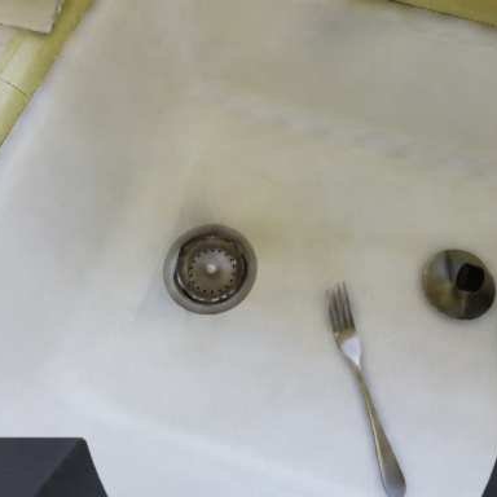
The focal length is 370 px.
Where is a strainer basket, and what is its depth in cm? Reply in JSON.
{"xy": [219, 260], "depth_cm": 43.5}
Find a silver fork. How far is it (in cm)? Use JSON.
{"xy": [387, 462], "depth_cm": 35.3}
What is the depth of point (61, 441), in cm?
4.7
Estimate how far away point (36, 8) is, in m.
0.291
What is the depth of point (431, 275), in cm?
40.7
